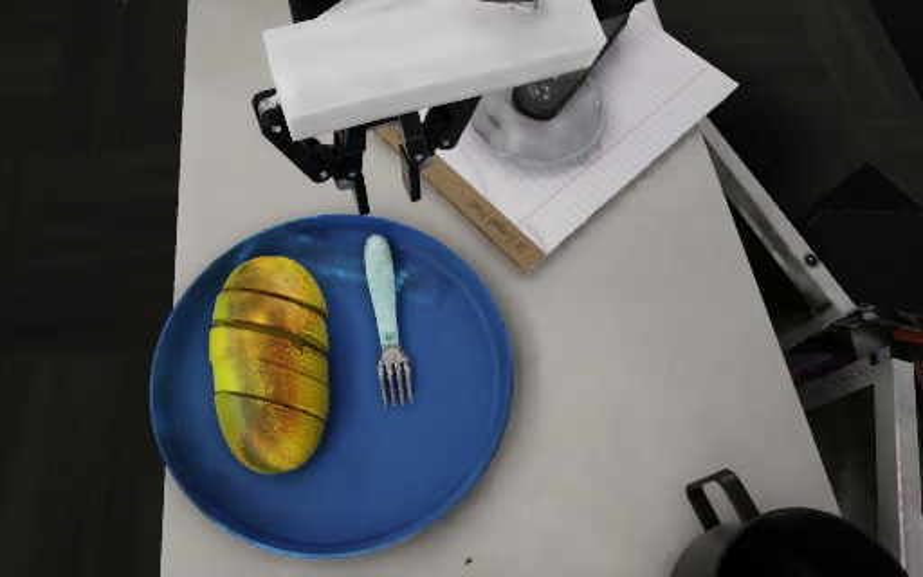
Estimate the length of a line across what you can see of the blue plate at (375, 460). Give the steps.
Actual size ≈ 25.0 cm
Edges: (204, 513), (459, 257)
Size in pixels = √((459 - 204)² + (513 - 257)²) = 361 px
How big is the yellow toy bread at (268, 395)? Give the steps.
Actual size ≈ 15.4 cm
Edges: (268, 256), (268, 474)
Size in pixels = 474 - 256 = 218 px
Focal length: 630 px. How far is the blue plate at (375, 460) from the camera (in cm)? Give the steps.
Distance from the camera = focal length · actual size / size in pixels = 630 · 25.0 / 361 = 43.6 cm
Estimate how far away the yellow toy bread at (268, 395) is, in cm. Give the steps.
Distance from the camera = focal length · actual size / size in pixels = 630 · 15.4 / 218 = 44.5 cm
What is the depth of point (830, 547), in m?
0.389
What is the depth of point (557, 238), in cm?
51.2
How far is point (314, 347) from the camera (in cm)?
44.2
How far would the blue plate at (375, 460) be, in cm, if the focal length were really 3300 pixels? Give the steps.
Distance from the camera = focal length · actual size / size in pixels = 3300 · 25.0 / 361 = 228.5 cm
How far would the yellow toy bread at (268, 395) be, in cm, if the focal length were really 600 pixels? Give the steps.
Distance from the camera = focal length · actual size / size in pixels = 600 · 15.4 / 218 = 42.4 cm
